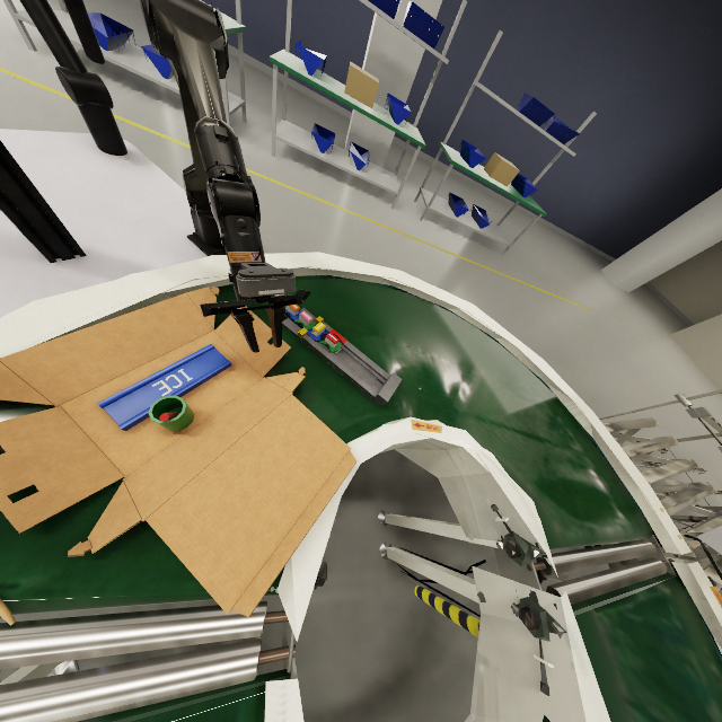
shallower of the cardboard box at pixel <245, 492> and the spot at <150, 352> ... cardboard box at pixel <245, 492>
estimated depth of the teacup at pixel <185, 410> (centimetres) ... 35.9
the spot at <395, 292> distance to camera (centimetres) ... 82.8
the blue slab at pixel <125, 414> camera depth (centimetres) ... 36.2
